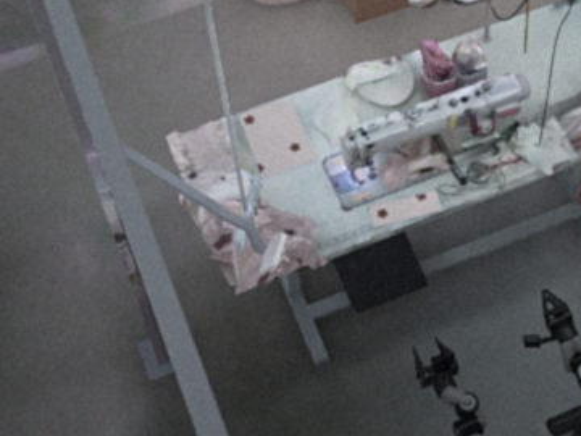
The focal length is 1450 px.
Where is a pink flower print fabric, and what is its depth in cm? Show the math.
Pixel: (286, 139)
Opposite edges: (250, 147), (303, 127)
Size in pixels = sqrt((303 - 250)**2 + (147 - 127)**2) = 57 px
Physical size ~ 16.4 cm
Depth = focal length * physical size / size in pixels = 1450 * 16.4 / 57 = 417.2 cm
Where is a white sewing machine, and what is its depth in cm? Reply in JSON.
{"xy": [444, 113], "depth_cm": 400.8}
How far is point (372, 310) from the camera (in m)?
4.75
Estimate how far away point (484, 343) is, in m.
4.69
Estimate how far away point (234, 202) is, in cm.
401.9
